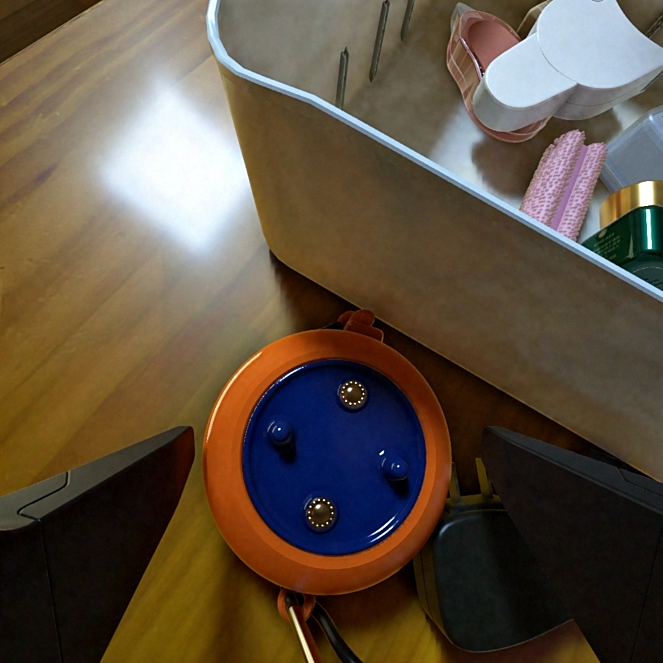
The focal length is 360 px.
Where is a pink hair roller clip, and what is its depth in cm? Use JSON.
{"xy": [575, 164], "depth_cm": 16.4}
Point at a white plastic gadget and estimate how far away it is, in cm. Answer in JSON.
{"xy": [589, 74], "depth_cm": 16.0}
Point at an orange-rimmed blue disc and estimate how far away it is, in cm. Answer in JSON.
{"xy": [335, 475], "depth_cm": 10.5}
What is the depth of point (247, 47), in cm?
9.3
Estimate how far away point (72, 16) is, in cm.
109.3
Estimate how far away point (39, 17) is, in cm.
107.4
